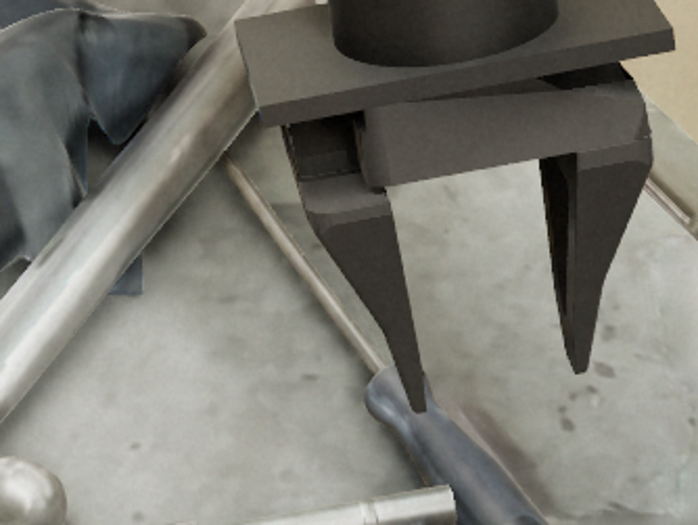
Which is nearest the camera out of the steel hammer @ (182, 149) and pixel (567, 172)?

Pixel (567, 172)

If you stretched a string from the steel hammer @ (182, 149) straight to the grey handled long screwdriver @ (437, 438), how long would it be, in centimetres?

Around 15.1 centimeters

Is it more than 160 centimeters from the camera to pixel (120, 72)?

No

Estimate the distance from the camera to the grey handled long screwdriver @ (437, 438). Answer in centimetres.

Around 99.3 centimeters

